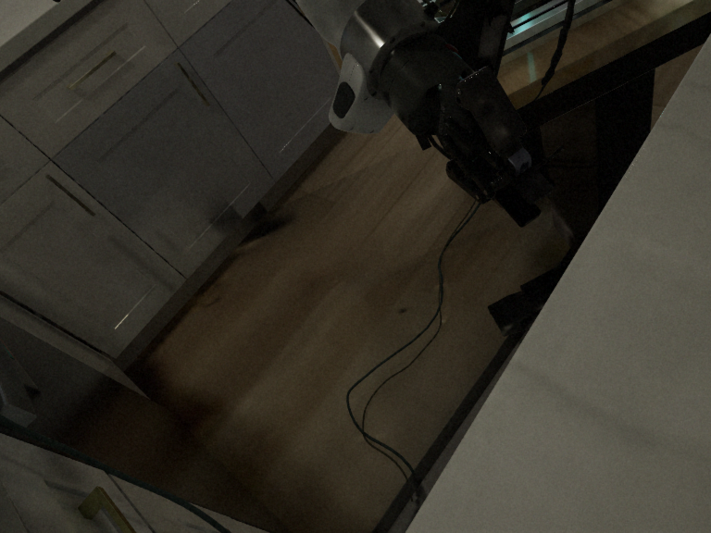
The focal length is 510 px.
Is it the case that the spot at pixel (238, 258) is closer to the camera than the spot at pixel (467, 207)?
no

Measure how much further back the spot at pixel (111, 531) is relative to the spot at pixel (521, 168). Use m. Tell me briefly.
The gap is 0.14 m.

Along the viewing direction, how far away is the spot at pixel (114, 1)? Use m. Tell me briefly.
I'd estimate 1.33 m.

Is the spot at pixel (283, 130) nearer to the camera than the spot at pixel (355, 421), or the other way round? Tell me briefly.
The spot at pixel (355, 421) is in front.

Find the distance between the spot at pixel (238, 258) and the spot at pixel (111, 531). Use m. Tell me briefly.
About 1.41 m apart.

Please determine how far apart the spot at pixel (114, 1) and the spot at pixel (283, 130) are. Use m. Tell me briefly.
Approximately 0.64 m.

